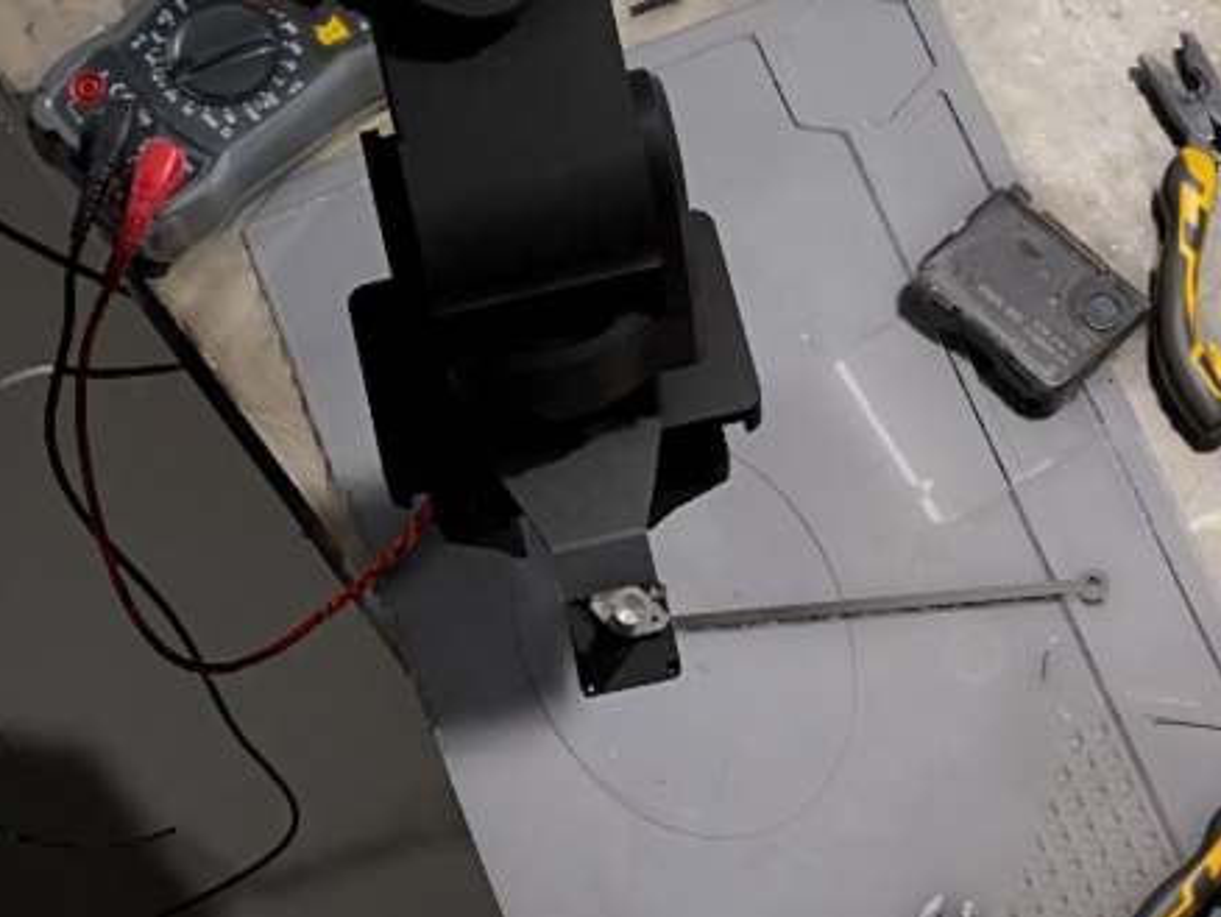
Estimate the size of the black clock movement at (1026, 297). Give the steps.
Physical span: about 6.0 cm
Edge pixels: (952, 231), (1102, 364)
Apparent span = sqrt((1102 - 952)^2 + (364 - 231)^2) = 200 px
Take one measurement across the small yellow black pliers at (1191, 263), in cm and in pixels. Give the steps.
Physical span: about 11.0 cm
Edge pixels: (1181, 92), (1202, 437)
Apparent span = sqrt((1202 - 1181)^2 + (437 - 92)^2) = 346 px
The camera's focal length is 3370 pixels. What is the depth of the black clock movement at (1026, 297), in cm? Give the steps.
Depth = focal length * physical span / apparent span = 3370 * 6.0 / 200 = 101.1 cm
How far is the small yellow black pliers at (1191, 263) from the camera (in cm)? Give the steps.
Depth = focal length * physical span / apparent span = 3370 * 11.0 / 346 = 107.1 cm
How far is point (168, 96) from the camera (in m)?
1.038
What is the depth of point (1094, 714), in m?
0.986
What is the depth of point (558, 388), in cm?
85.5
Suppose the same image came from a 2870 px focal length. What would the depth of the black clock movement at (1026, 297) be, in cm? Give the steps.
Depth = focal length * physical span / apparent span = 2870 * 6.0 / 200 = 86.1 cm
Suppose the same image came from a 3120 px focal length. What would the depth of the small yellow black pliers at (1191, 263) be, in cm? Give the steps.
Depth = focal length * physical span / apparent span = 3120 * 11.0 / 346 = 99.2 cm
